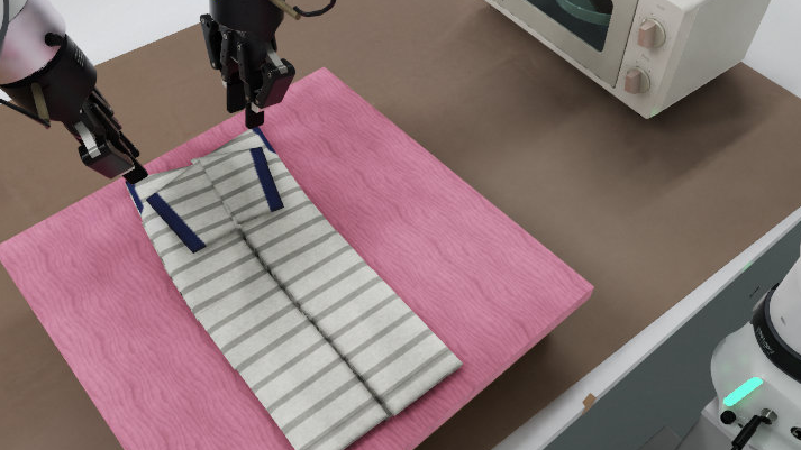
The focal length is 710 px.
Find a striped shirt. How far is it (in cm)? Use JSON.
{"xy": [227, 214], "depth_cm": 75.7}
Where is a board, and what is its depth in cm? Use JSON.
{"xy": [160, 349], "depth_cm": 67.7}
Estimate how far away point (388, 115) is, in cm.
100.1
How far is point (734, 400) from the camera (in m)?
0.817
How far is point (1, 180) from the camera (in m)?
0.933
